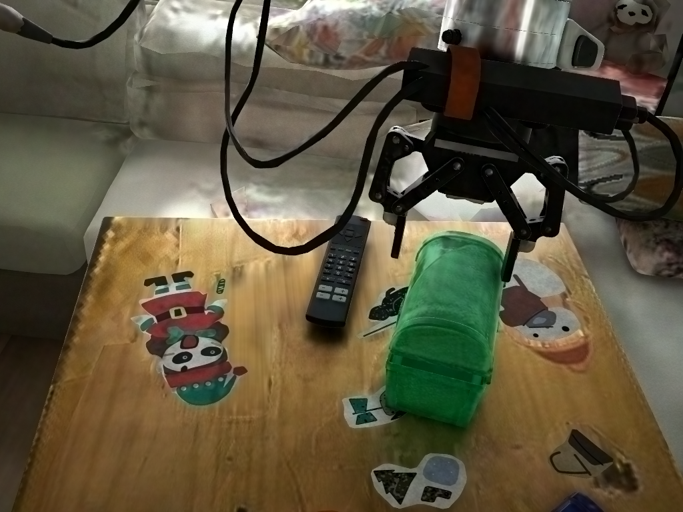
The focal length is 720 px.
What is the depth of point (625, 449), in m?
0.581
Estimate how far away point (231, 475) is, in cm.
54.1
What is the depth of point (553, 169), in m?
0.444
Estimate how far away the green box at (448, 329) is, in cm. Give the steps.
Actual size: about 15.8 cm
Endpoints: (425, 417), (474, 234)
Apparent size = sqrt((474 - 425)^2 + (417 - 234)^2) = 189 px
Distance = focal length * actual size / apparent size = 720 * 15.8 / 189 = 60.2 cm
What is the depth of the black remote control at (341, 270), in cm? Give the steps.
Actual size: about 3.7 cm
Endpoints: (320, 266), (358, 275)
Apparent size = sqrt((358 - 320)^2 + (275 - 266)^2) = 39 px
Distance = focal length * actual size / apparent size = 720 * 3.7 / 39 = 68.3 cm
